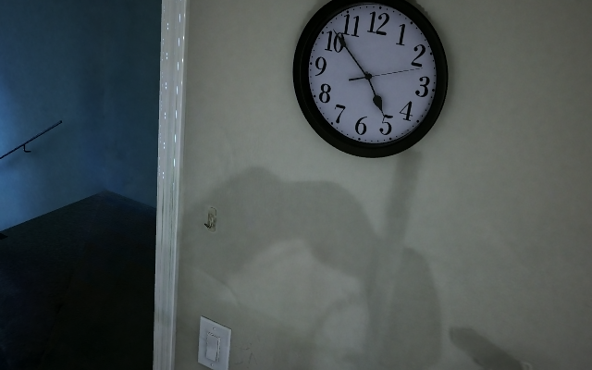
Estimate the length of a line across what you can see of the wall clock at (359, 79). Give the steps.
Real span: about 24.8 cm
Edge pixels: (293, 79), (448, 79)
Apparent span = 448 - 293 = 155 px
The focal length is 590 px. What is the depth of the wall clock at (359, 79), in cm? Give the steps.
Distance = focal length * real span / apparent span = 590 * 24.8 / 155 = 94.4 cm
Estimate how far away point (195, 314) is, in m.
1.274
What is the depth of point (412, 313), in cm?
101.4
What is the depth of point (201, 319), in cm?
125.9
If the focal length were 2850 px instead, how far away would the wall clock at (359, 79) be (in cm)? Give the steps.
Distance = focal length * real span / apparent span = 2850 * 24.8 / 155 = 456.0 cm
